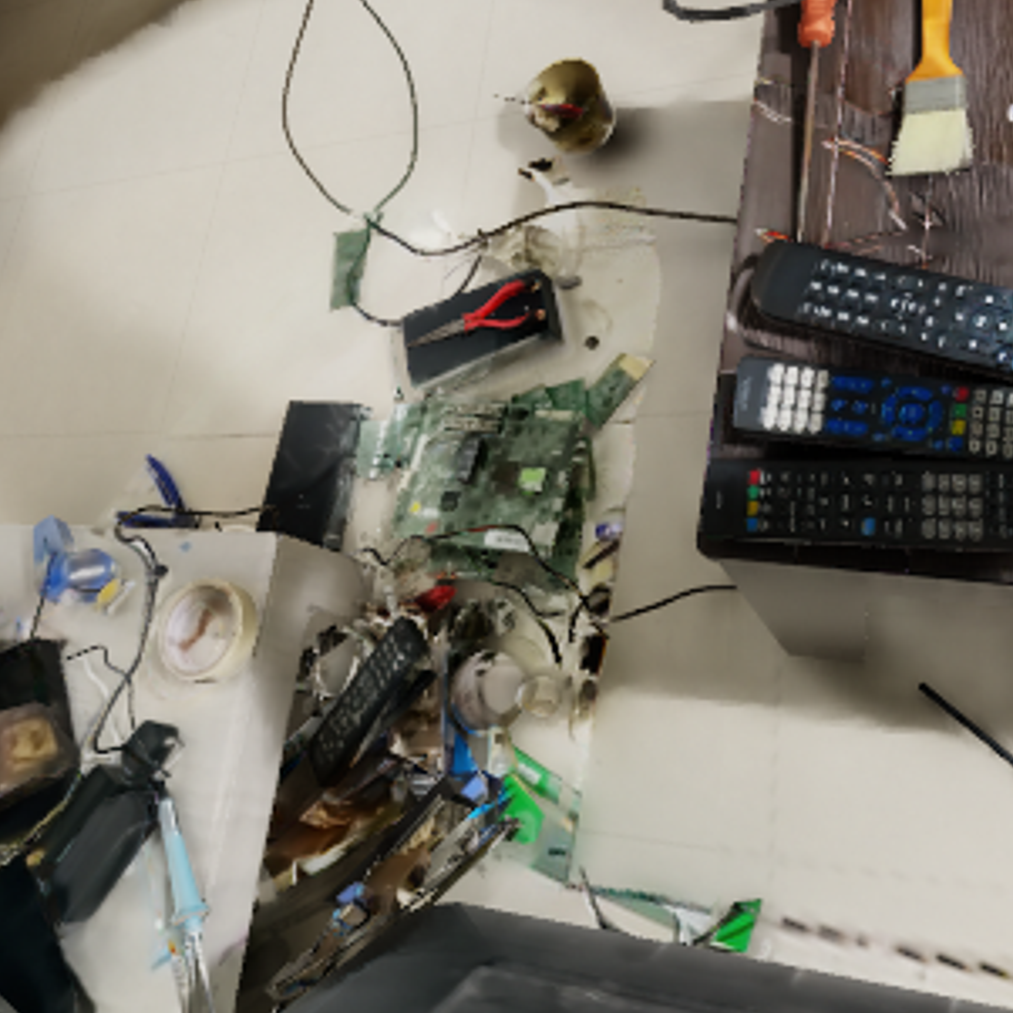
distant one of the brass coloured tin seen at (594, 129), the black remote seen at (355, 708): brass coloured tin
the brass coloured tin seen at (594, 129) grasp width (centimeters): 11
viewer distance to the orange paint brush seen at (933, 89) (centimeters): 62
